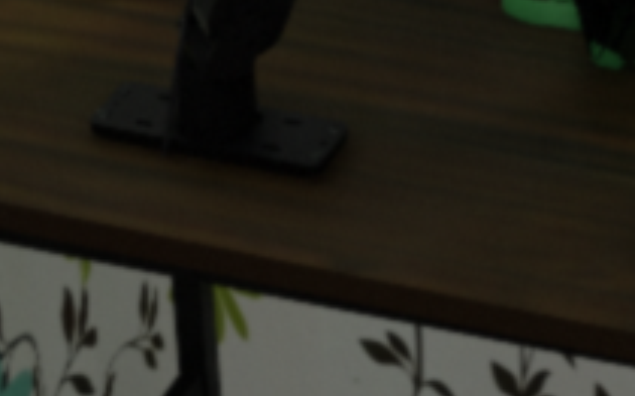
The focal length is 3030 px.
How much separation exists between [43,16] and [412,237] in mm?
468

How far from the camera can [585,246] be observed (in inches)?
88.55

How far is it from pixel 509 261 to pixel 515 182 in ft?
0.352

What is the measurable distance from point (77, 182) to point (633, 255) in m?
0.439

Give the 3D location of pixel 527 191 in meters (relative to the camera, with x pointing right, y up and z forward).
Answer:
(0.161, 0.005, 2.315)

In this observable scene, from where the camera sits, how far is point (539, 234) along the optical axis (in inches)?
89.18

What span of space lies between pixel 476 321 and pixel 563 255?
8.8cm

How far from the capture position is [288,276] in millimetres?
2256

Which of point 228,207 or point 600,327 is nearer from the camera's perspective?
point 600,327

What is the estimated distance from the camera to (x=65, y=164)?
2375 mm

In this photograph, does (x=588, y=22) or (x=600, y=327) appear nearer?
(x=600, y=327)

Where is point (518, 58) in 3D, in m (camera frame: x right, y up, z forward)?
(0.165, 0.114, 2.483)

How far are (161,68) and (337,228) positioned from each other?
28.6 centimetres

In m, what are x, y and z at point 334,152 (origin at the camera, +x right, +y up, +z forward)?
(0.013, 0.035, 2.355)

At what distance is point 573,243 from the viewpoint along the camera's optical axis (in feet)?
7.392

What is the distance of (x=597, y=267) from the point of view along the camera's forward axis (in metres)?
2.225

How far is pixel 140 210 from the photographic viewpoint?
2316mm

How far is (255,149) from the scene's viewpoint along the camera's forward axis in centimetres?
235.3

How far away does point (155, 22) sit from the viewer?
8.393 ft

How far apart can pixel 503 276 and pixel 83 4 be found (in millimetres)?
547
